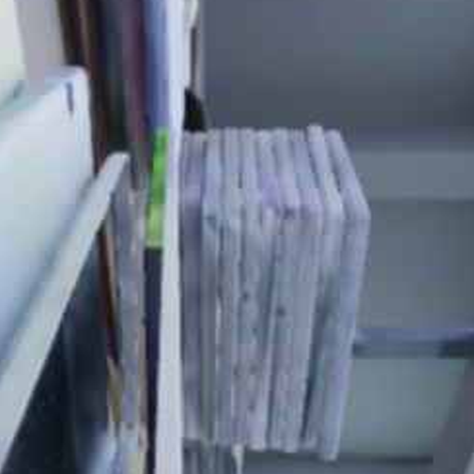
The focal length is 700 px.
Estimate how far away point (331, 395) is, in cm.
57.0
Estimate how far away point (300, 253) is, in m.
0.516
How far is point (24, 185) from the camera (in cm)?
18.6
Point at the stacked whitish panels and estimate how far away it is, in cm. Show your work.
Pixel: (278, 352)
Edges: (282, 419), (286, 134)
Apparent span = √((286 − 282)² + (419 − 134)²) = 285 px
Physical span ≈ 24.3 cm
Depth = focal length × physical span / apparent span = 700 × 24.3 / 285 = 59.7 cm
